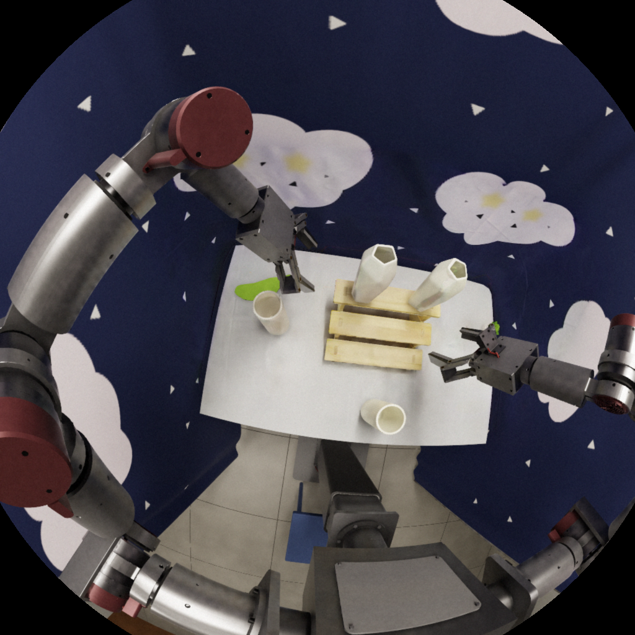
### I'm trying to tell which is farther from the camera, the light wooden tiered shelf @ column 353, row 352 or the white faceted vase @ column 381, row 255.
The light wooden tiered shelf

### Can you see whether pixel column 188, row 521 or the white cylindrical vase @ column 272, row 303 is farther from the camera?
Pixel column 188, row 521

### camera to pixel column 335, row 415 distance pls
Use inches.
Approximately 29.1 inches

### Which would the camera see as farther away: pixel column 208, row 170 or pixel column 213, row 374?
Pixel column 213, row 374

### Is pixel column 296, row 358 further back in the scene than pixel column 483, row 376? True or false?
True

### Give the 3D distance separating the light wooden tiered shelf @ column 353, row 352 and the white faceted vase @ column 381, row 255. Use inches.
Approximately 12.8 inches

